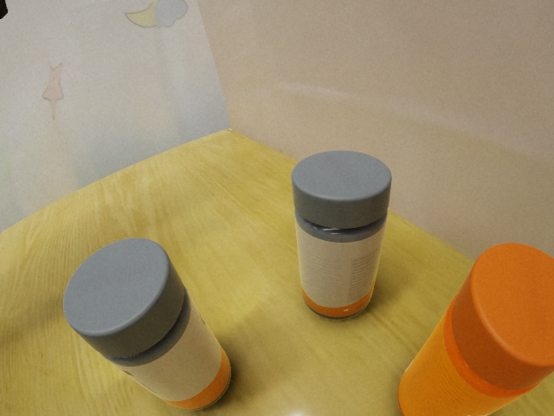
Between the grey jar lid near (119, 288) and the vitamin jar lid near (339, 187), the greater distance from the camera belongs to the vitamin jar lid.
The direct distance between the grey jar lid near (119, 288) and the vitamin jar lid near (339, 187) works out to 9.9 cm.
Between the spot at (197, 272) and the spot at (92, 290), the one closer to the camera is the spot at (92, 290).
